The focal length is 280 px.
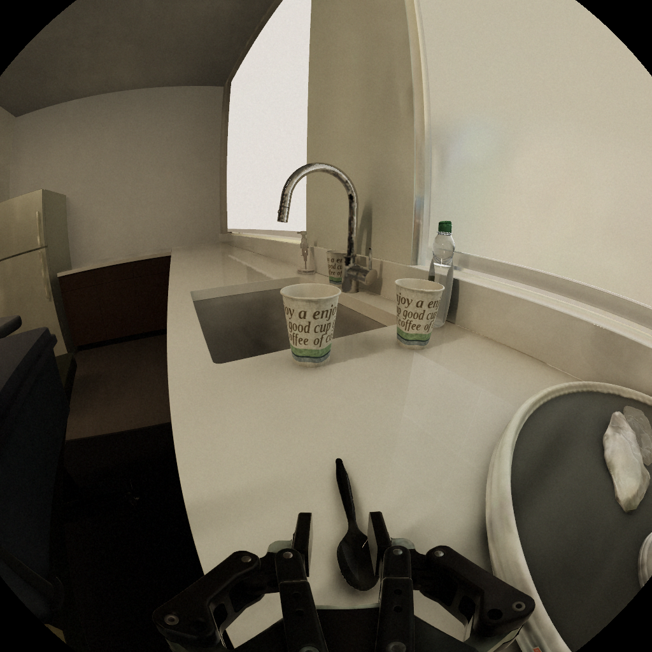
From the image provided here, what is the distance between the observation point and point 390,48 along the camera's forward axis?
540 mm

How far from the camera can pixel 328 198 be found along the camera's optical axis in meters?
1.003

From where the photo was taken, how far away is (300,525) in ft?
0.412

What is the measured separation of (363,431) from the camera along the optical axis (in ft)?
0.963

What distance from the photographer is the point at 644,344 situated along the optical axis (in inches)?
9.50

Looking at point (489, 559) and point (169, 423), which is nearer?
point (489, 559)

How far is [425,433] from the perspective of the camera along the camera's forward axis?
0.286 meters

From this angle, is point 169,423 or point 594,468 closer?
point 594,468

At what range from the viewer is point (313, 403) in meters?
0.340

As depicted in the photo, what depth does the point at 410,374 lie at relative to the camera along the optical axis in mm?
407

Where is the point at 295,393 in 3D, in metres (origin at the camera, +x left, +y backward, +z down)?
(0.040, -0.362, 0.088)

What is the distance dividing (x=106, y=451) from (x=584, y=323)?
1.972 metres

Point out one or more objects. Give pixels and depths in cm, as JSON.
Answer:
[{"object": "patterned cup", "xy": [415, 300], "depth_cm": 44.2}, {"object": "black spoon", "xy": [349, 562], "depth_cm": 15.1}, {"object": "tap spout", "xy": [288, 189], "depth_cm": 65.5}, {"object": "paper cup", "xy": [311, 327], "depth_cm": 39.1}, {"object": "soap dispenser", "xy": [304, 251], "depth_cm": 109.6}]

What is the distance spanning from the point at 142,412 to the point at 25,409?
1.490 m

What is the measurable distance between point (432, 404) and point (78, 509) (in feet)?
5.044

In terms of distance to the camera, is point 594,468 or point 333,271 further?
point 333,271

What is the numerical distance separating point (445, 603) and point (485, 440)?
0.228 m

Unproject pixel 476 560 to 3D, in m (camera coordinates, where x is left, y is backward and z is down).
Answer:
(-0.113, -0.139, 0.176)
